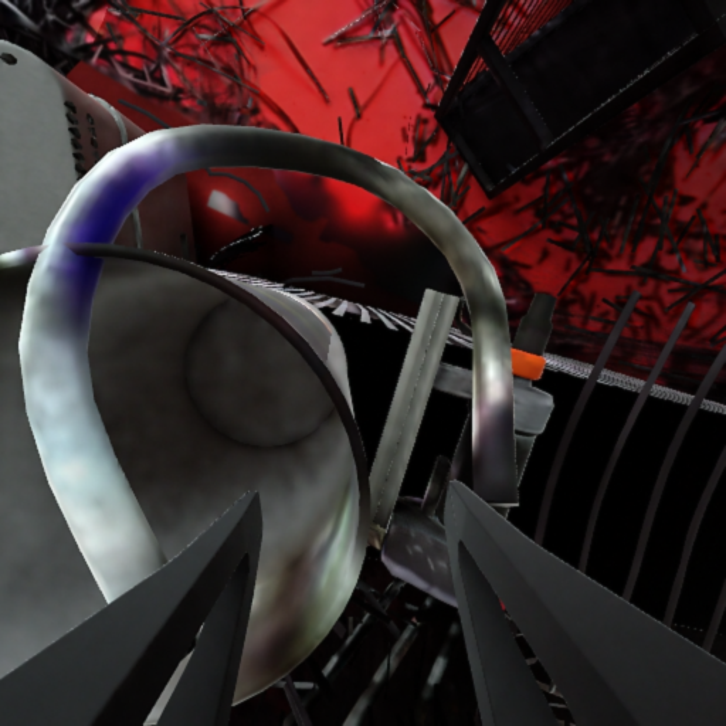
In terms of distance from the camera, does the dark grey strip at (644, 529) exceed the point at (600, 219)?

no

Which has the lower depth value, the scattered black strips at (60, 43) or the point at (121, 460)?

the point at (121, 460)

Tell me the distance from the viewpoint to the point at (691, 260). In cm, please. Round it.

approx. 80 centimeters

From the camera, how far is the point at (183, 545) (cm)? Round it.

approx. 19 centimeters

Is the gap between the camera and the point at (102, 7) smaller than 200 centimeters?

yes

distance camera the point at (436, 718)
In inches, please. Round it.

approx. 22 inches

